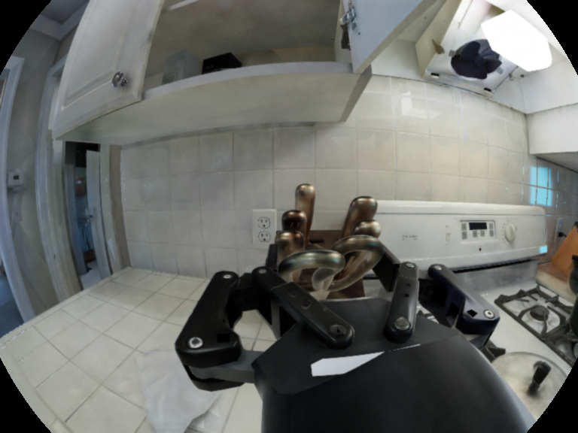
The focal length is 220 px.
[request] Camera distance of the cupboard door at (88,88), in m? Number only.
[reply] 0.28
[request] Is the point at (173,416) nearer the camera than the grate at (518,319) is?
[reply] yes
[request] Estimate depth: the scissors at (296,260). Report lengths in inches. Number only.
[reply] 5
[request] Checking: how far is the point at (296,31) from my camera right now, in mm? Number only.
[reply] 420
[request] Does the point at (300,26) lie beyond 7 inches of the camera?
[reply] yes
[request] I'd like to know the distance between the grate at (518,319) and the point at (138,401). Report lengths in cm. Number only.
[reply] 80
